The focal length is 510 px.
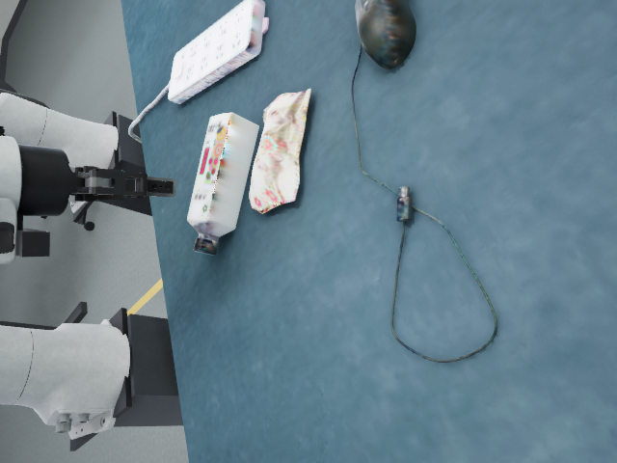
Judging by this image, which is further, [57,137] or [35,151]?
[57,137]

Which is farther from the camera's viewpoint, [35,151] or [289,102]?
[289,102]

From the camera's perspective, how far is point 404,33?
522 mm

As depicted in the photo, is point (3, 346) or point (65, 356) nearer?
point (3, 346)

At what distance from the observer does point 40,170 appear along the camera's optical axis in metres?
0.515

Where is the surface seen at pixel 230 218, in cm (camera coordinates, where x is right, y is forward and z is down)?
(-10.4, 67.7, -1.7)

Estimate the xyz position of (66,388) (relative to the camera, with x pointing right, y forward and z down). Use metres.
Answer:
(-0.358, 0.749, 0.231)

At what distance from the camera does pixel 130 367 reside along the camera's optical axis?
2.648 feet

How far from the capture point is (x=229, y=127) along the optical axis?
2.194 feet

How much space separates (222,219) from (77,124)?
0.559m

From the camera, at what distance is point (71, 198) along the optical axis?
1.132m

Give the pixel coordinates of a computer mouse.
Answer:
(390, 42)

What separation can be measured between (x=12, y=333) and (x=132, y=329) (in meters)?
0.176

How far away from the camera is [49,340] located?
0.754m

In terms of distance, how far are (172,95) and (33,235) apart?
44.6cm

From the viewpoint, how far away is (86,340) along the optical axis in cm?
79.0

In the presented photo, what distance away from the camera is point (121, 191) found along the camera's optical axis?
0.537 meters

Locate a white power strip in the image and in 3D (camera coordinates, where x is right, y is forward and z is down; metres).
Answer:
[198,64], at (-0.182, 0.834, -0.275)

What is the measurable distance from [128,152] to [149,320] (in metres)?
0.397
